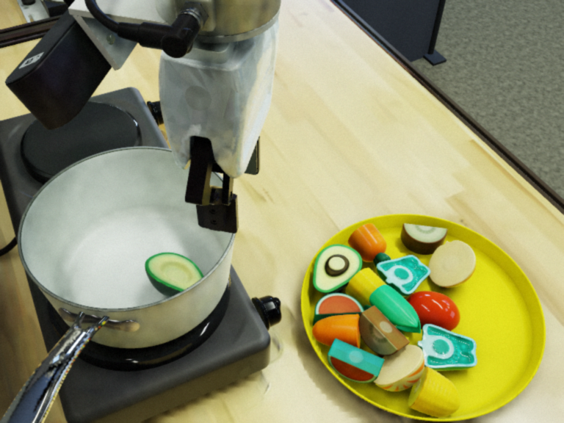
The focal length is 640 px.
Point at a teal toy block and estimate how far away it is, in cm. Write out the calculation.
Position in the image: (354, 366)
Opposite edges: (328, 353), (378, 374)
Size in pixels = √((378 - 328)² + (374 - 353)²) = 54 px
Actual size ≈ 5.1 cm
Distance from the camera = focal length × actual size / size in pixels = 640 × 5.1 / 54 = 60.4 cm
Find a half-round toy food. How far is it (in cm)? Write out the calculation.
Position in the image: (413, 241)
Opposite edges: (400, 237), (444, 242)
Size in pixels = √((444 - 400)² + (242 - 237)²) = 44 px
Actual size ≈ 4.9 cm
Distance from the camera = focal length × actual size / size in pixels = 640 × 4.9 / 44 = 71.3 cm
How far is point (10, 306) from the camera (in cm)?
67.1
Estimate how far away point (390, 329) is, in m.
0.62
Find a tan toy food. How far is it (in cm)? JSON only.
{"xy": [451, 262], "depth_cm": 68.5}
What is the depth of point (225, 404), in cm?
60.4
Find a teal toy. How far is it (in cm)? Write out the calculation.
Position in the image: (443, 355)
Opposite edges: (417, 341), (477, 362)
Size in pixels = √((477 - 417)² + (362 - 341)²) = 64 px
Actual size ≈ 5.9 cm
Distance from the camera = focal length × actual size / size in pixels = 640 × 5.9 / 64 = 59.0 cm
